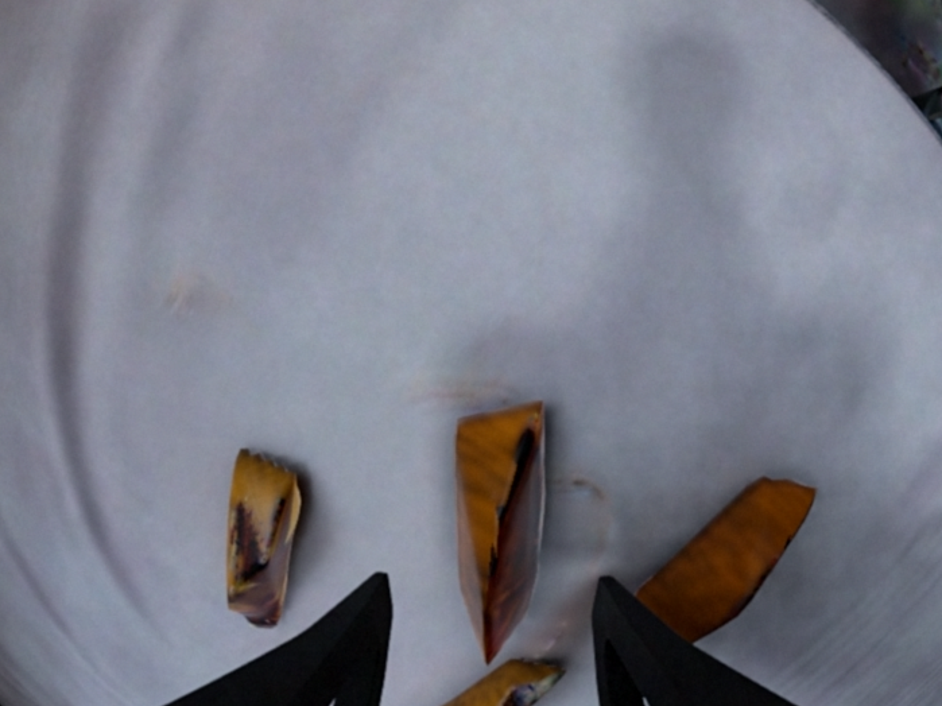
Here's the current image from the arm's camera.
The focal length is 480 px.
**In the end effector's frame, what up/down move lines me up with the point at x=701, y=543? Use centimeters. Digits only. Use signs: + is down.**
1.4

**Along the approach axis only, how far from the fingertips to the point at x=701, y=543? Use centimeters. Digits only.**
3.5

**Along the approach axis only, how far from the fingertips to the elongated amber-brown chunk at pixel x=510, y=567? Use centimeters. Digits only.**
1.9

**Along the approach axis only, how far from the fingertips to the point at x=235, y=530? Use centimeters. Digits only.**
2.5

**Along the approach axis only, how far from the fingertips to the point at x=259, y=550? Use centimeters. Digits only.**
1.9

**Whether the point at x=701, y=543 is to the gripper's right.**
Yep.

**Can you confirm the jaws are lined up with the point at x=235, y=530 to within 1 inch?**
Nope.

